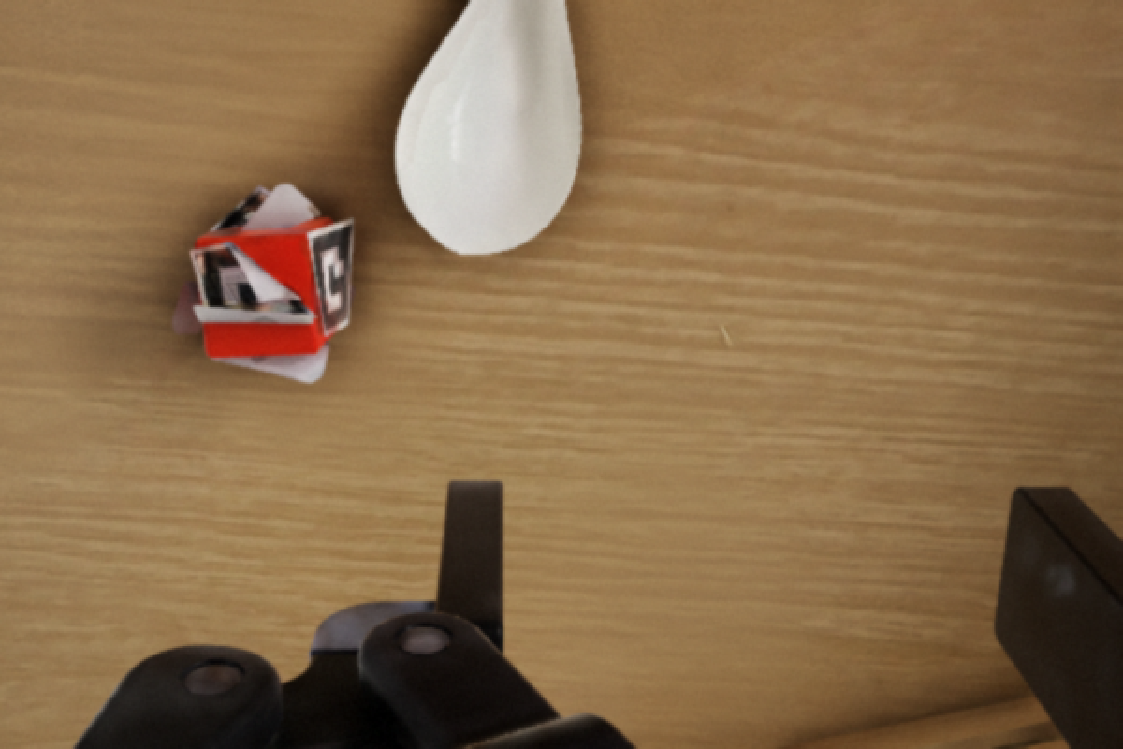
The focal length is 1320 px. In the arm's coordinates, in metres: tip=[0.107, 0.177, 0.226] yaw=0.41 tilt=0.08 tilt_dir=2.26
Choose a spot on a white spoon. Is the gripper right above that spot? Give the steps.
White spoon: at (515, 126)
Going straight down, the gripper lands at: (645, 278)
Offset right in the image: about -0.035 m
Offset up in the image: about 0.039 m
Image right, in the arm's axes = (cos(yaw), sin(yaw)) = (cos(0.41), sin(0.41)) = (0.917, 0.399)
Image up, in the arm's axes = (-sin(yaw), cos(yaw)) = (-0.399, 0.917)
Move = offset right * image right + offset up * image up = -0.035 * (0.917, 0.399) + 0.039 * (-0.399, 0.917) = (-0.048, 0.022) m
Target = tip + move = (0.107, 0.177) + (-0.048, 0.022) = (0.059, 0.199) m
Length of the move = sqrt((-0.048)^2 + 0.022^2) = 0.053 m
Lined up (within 0.02 m)? 0.053 >= 0.02, so no
